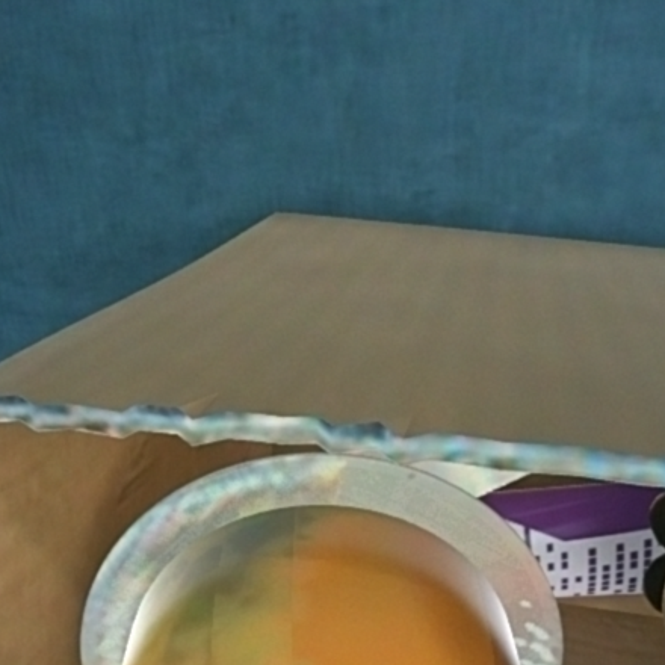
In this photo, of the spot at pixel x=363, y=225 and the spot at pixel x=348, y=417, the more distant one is the spot at pixel x=363, y=225.
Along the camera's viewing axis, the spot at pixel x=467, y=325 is 0.142 m out.
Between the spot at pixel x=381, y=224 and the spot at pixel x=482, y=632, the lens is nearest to the spot at pixel x=482, y=632.
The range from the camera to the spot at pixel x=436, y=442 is 0.088 m.
